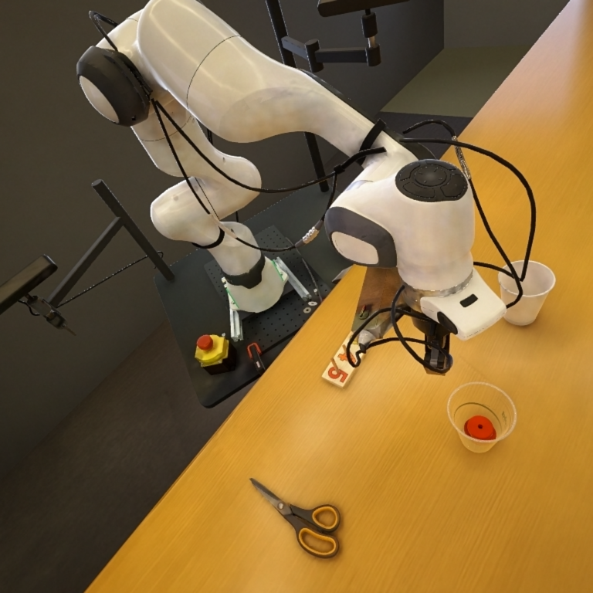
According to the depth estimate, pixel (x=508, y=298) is 0.720 m from the camera.
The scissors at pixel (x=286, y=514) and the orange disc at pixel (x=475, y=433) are 0.343 m apart.
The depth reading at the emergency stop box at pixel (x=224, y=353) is 0.985 m.
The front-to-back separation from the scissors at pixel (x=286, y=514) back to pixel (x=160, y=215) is 0.150 m.
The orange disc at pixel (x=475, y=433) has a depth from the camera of 0.618 m.
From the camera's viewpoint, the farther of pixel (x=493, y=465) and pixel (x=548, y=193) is pixel (x=548, y=193).
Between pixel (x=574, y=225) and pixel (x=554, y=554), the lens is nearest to pixel (x=554, y=554).
